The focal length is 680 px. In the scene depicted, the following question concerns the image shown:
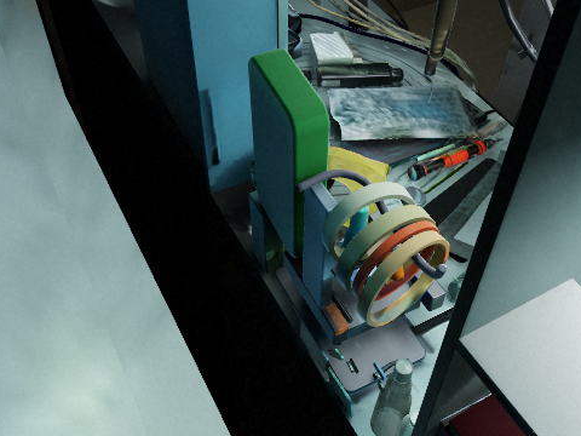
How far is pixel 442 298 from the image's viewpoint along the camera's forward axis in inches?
22.37

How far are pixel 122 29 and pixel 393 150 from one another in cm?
43.0

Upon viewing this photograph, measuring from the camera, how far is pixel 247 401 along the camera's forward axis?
116.2 centimetres

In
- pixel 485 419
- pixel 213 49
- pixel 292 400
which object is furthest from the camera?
pixel 292 400

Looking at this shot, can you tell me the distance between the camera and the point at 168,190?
0.97 metres

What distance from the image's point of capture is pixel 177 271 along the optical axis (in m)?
1.20

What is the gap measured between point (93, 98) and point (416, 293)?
108.4 cm

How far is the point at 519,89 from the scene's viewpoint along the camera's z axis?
131.7 centimetres

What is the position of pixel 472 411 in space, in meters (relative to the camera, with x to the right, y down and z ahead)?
(0.110, 0.117, 0.406)

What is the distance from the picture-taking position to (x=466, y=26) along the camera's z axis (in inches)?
89.45

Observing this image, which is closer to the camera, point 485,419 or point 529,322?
point 529,322

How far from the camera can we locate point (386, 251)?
43.1 centimetres

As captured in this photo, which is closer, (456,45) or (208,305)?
(208,305)

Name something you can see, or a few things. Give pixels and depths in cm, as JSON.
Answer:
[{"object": "green grey slab", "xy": [285, 116], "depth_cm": 45.4}, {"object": "bubble wrap pouch", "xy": [446, 120], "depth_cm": 77.0}]

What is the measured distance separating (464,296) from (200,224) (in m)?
0.57

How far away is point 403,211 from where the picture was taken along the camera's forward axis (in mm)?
447

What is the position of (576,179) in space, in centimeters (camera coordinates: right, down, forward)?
(11.8, -1.6, 27.6)

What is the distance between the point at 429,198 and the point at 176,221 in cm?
42.7
